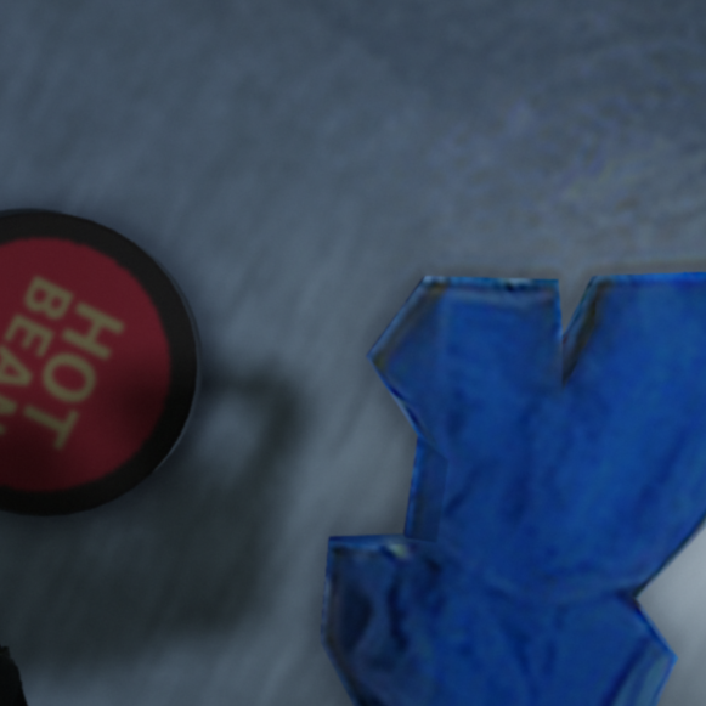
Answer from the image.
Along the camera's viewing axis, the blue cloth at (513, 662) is 7.8 inches out.
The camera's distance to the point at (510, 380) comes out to 7.7 inches.
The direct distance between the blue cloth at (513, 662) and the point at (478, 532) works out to 1.3 inches.
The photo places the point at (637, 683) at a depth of 7.9 inches.
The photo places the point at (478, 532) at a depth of 7.7 inches.
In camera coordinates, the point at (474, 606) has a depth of 7.8 inches.
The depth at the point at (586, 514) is 7.8 inches.
